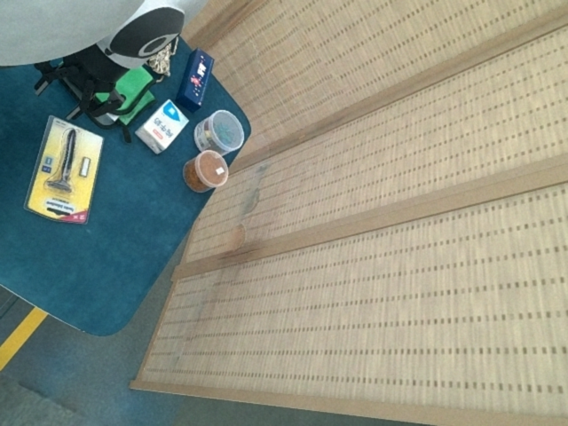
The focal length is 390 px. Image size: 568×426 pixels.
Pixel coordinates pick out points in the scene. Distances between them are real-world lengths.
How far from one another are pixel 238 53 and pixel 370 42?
517 mm

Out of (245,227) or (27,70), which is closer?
(27,70)

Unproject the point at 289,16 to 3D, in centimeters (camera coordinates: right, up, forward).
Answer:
(2.0, 67.1, 134.1)

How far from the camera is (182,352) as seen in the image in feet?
4.509

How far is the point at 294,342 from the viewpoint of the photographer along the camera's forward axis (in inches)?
41.41

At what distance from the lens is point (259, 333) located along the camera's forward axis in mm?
1161

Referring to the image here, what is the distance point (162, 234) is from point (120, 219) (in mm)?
96

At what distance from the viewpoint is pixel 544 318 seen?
27.15 inches

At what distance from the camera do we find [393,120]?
1.249 m

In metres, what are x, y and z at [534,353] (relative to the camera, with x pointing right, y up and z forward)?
(0.429, -0.241, 0.672)

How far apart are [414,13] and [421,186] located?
537 millimetres

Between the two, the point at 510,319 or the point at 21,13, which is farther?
the point at 510,319

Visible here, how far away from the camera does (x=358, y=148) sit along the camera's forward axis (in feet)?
4.255

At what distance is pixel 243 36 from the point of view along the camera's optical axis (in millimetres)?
1456

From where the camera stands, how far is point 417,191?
1.035 metres

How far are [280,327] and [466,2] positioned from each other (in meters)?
1.046

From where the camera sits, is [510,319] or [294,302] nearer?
[510,319]

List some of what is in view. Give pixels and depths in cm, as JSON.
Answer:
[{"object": "dark blue box", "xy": [196, 87], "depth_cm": 95.9}, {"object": "clear plastic tub", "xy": [201, 135], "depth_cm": 94.4}, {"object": "yellow razor package", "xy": [54, 201], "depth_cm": 69.5}]
